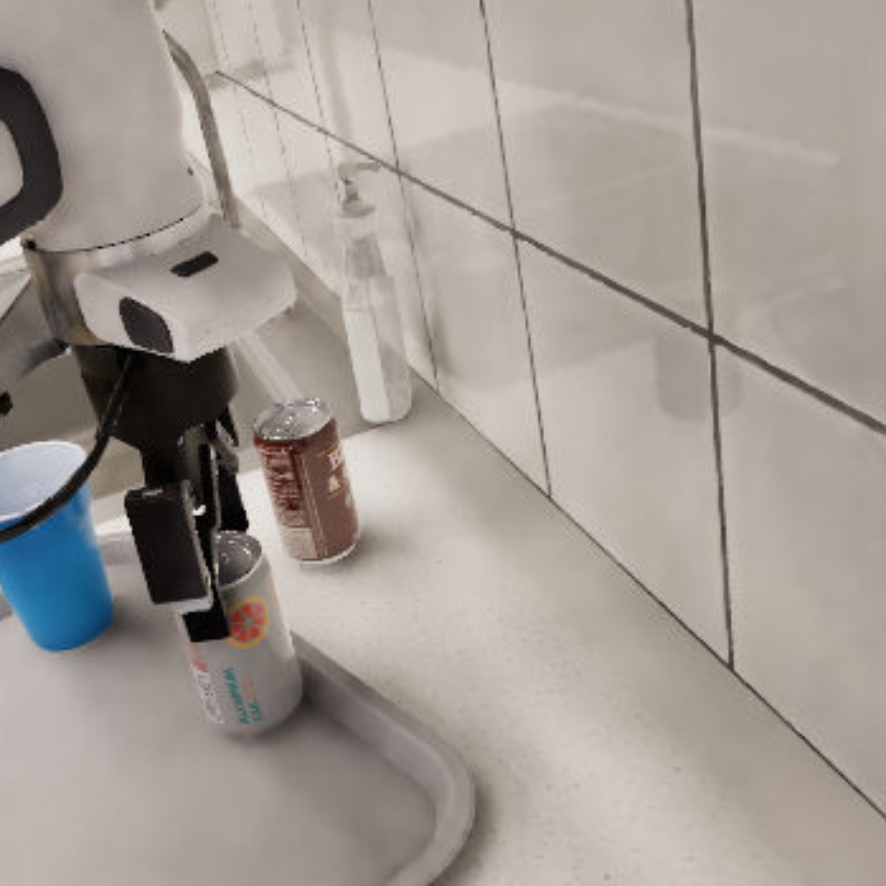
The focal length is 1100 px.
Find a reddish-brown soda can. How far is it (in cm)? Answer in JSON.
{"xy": [328, 534], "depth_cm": 74.4}
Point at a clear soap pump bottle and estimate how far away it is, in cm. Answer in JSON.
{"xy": [376, 341], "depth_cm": 87.1}
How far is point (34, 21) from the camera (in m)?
0.431
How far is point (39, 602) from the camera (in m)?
0.698
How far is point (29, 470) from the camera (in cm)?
74.1
